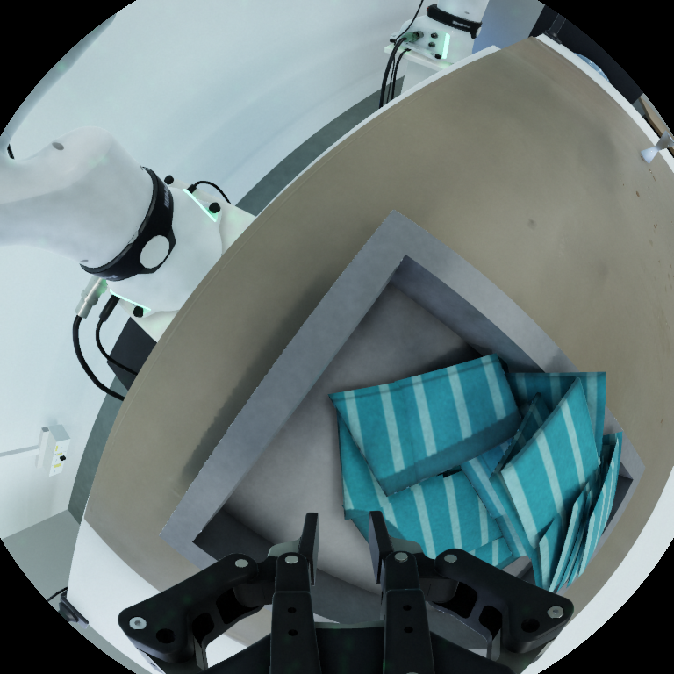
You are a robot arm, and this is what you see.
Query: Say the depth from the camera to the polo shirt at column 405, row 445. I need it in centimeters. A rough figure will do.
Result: Depth: 17 centimeters.
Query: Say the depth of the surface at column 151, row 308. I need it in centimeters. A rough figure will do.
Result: Depth: 30 centimeters.
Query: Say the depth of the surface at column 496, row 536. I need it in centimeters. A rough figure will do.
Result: Depth: 17 centimeters.
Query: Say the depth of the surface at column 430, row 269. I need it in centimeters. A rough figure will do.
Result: Depth: 15 centimeters.
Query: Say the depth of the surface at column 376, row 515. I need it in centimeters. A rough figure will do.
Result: Depth: 11 centimeters.
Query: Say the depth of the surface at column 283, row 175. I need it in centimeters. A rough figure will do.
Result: Depth: 103 centimeters.
